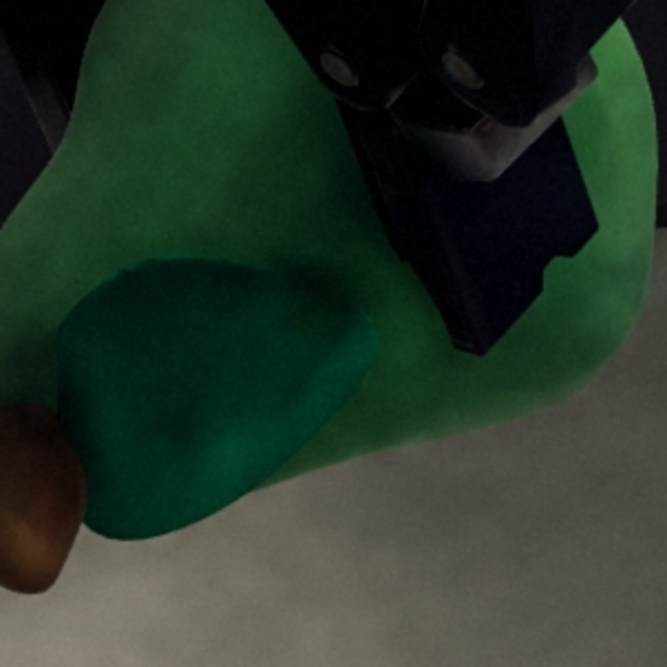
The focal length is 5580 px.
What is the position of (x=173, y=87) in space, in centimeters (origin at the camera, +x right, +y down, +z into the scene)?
(-1.6, -2.5, 56.3)

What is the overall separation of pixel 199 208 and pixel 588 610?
135 millimetres

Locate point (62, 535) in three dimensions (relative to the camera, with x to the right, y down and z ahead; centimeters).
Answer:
(-2.7, 2.0, 55.4)

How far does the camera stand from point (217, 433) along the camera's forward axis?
0.561 metres

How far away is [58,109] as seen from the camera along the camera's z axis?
59.1 cm

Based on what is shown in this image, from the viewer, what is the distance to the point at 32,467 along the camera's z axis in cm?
55.2

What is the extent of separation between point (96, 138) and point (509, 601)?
5.29 inches

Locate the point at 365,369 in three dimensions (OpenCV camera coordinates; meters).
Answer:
(0.003, 0.004, 0.564)

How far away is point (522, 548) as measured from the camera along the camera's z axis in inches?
27.29

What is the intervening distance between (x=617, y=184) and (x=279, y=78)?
0.041m

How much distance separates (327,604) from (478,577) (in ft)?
0.065

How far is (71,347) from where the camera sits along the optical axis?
1.818 ft

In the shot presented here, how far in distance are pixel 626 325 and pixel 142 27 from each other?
0.199 feet

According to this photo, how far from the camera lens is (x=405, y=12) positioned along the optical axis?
0.534m

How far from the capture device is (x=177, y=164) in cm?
55.9

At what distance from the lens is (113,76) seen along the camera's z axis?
56.8 centimetres

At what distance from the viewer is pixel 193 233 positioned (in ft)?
1.829

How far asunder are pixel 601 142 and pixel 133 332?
0.055 m
